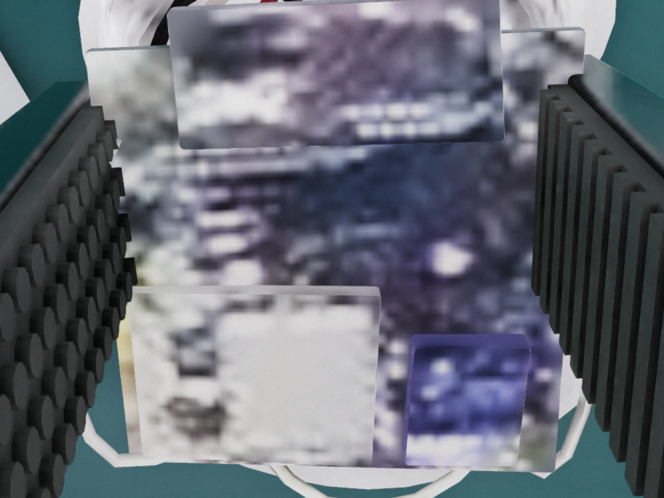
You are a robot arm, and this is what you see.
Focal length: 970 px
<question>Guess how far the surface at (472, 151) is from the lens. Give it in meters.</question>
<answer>0.100</answer>
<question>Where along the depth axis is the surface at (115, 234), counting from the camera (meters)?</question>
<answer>0.098</answer>
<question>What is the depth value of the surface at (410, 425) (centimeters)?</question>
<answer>10.9</answer>
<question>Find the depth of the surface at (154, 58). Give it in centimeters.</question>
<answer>9.5</answer>
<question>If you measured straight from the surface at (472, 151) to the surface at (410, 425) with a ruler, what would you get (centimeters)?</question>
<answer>3.2</answer>
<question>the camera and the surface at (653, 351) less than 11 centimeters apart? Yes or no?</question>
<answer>Yes</answer>
